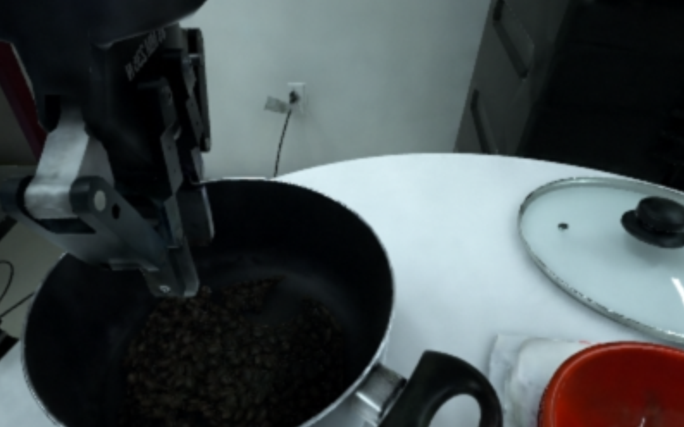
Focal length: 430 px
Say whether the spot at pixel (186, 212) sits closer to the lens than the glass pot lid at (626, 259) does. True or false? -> True
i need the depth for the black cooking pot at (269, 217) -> 0.409m
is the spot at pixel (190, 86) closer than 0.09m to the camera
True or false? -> False
